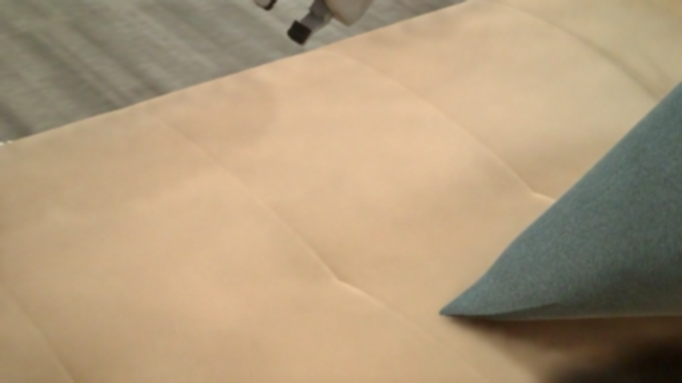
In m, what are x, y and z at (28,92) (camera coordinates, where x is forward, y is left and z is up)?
(1.789, 0.444, 0.141)

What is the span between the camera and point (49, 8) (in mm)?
2007

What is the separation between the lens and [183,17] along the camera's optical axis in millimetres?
2011

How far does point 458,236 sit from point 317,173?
11.8 cm

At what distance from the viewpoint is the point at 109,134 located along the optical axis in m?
0.959

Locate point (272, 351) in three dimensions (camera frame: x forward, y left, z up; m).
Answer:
(0.771, 0.042, -0.098)

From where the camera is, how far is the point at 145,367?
758mm

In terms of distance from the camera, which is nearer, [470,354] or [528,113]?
[470,354]

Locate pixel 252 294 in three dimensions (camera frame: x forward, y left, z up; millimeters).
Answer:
(819, 58, -67)

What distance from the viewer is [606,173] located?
771 millimetres

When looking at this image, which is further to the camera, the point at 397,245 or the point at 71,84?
the point at 71,84

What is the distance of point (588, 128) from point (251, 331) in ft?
1.236

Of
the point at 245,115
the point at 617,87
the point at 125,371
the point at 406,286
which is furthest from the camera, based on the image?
the point at 617,87

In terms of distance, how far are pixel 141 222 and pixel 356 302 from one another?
16.0cm

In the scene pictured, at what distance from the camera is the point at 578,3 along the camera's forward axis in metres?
1.202

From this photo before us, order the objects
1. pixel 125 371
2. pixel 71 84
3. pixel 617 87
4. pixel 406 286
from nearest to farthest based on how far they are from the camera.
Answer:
pixel 125 371, pixel 406 286, pixel 617 87, pixel 71 84

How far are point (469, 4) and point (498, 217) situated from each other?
1.175 feet

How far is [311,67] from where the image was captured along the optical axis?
1073mm

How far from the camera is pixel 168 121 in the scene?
980 millimetres

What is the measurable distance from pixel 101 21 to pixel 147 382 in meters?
1.318

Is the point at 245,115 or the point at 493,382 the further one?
the point at 245,115

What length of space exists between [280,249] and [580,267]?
0.709 ft

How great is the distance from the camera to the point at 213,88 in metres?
1.039
